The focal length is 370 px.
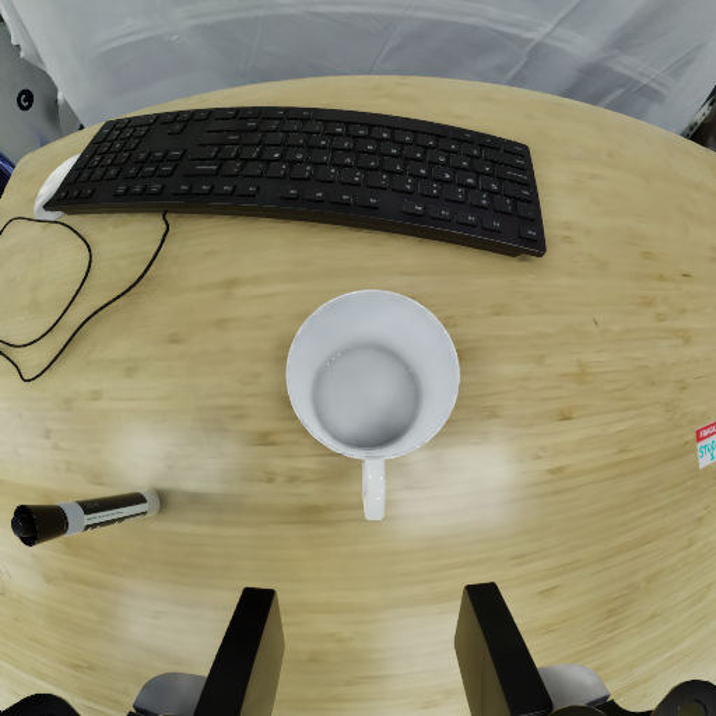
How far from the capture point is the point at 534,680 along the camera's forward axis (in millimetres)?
38

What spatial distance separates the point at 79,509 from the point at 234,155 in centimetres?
26.6

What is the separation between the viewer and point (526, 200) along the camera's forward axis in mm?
249

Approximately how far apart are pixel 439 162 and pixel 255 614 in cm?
29.4

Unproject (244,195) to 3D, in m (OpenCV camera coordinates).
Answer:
(-0.082, -0.118, 0.241)

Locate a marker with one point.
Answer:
(112,509)

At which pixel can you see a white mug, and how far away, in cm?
(354,385), 22.1 cm

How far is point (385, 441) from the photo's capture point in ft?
0.701

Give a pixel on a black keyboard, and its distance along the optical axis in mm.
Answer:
(330,175), 247 mm

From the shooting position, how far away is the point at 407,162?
257 millimetres

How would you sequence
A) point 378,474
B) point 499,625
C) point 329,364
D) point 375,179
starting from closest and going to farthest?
point 499,625 < point 378,474 < point 329,364 < point 375,179

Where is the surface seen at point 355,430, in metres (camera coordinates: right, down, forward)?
(-0.001, 0.042, 0.215)

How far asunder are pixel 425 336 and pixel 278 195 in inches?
5.89

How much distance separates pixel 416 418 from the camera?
0.700 feet

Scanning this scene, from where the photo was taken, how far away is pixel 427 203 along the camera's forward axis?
0.800 ft

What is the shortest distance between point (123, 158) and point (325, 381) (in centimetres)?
27.8

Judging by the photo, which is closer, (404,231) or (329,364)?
(329,364)

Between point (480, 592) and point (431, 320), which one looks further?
point (431, 320)

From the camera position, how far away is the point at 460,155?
0.850ft

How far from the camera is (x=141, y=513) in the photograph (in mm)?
188
